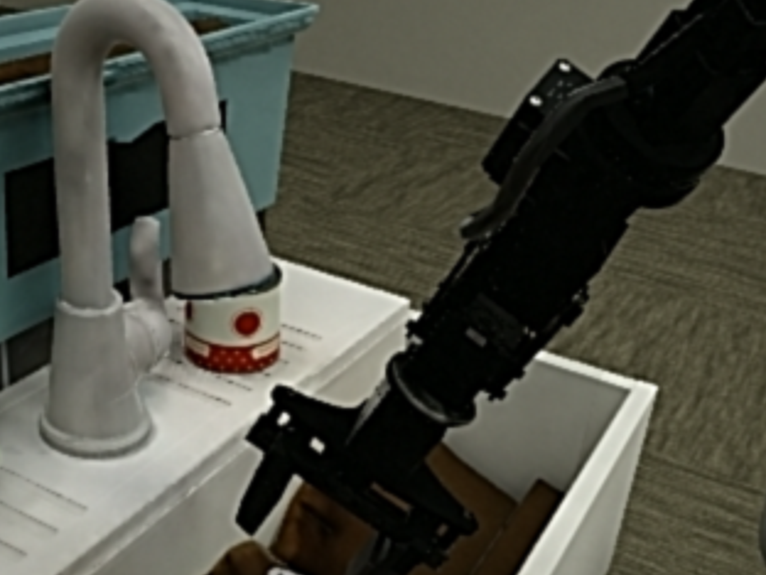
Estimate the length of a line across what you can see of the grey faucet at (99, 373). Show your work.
True size ~ 7.0 cm
Edges: (91, 459), (106, 305)
Size in the image = sqrt((106 - 91)**2 + (459 - 305)**2) = 155 px
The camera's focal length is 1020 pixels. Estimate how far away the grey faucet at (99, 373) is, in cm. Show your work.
Distance from the camera = focal length * true size / size in the image = 1020 * 7.0 / 155 = 46.1 cm
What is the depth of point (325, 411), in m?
0.43
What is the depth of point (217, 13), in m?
0.59
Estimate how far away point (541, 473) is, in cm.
62.9
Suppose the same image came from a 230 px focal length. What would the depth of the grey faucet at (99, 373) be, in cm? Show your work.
Distance from the camera = focal length * true size / size in the image = 230 * 7.0 / 155 = 10.4 cm
